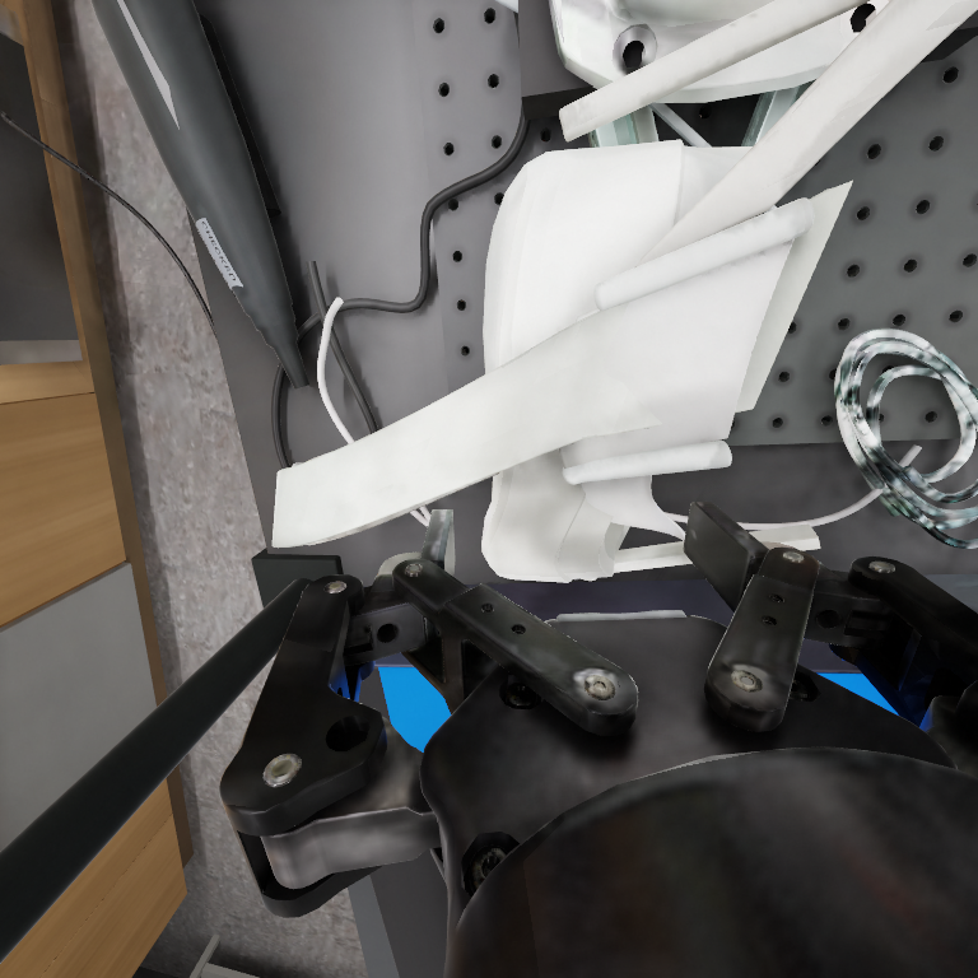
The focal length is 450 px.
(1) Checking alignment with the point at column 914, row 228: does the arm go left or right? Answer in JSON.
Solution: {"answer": "right"}
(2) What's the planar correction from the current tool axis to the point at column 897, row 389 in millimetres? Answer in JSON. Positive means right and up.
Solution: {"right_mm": 192, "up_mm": 34}
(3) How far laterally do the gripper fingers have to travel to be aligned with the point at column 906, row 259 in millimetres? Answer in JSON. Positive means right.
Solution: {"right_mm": 180}
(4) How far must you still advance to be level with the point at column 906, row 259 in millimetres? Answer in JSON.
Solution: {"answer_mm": 85}
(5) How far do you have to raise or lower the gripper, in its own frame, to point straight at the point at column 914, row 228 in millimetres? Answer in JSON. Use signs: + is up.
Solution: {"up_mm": 110}
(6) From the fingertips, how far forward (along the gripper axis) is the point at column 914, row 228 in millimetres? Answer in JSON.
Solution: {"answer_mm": 86}
